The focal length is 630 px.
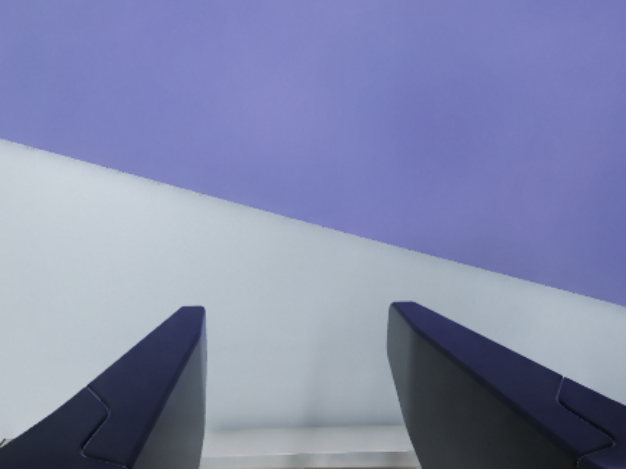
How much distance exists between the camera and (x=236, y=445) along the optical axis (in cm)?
25.0

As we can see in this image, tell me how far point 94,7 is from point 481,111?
16.7 cm

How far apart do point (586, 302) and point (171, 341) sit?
234mm

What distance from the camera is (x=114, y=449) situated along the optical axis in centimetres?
6.1

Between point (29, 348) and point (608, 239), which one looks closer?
point (29, 348)

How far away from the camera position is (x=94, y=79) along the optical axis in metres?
0.25

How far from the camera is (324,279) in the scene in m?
0.27

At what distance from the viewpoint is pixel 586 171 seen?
27.5 cm

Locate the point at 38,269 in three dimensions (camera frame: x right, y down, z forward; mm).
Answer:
(-115, 15, 252)

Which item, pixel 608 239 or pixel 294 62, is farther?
pixel 608 239

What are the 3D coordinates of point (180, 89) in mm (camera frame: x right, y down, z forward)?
(-55, -60, 252)

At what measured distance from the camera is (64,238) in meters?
0.25

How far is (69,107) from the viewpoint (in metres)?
0.25

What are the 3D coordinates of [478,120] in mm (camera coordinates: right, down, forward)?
(68, -48, 268)

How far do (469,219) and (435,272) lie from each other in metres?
0.03

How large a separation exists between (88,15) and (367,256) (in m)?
0.15

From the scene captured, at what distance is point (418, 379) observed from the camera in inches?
3.85

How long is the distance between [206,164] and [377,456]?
131mm

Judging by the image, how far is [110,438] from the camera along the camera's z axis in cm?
6.3

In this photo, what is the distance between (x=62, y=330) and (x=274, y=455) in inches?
3.95
